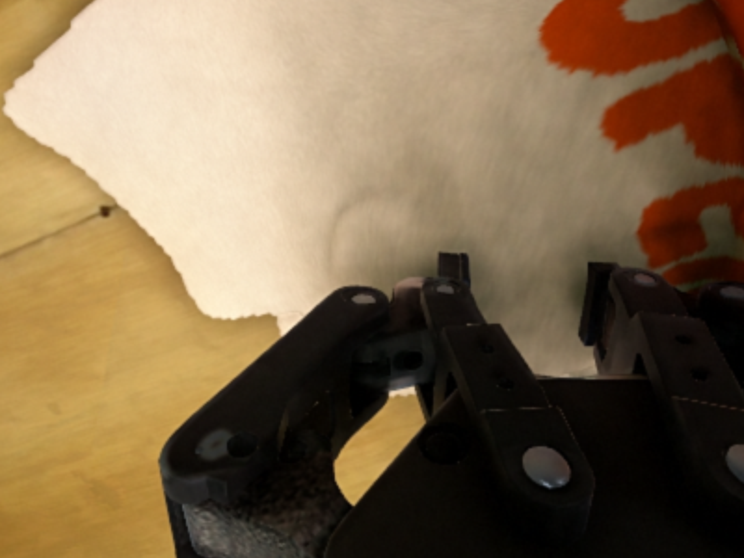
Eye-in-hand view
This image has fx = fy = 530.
Pointing the TCP at the point at <13, 449> means moving it in the image down.
The off-center distance of the point at <13, 449> from the gripper centerline is 9 inches to the left.
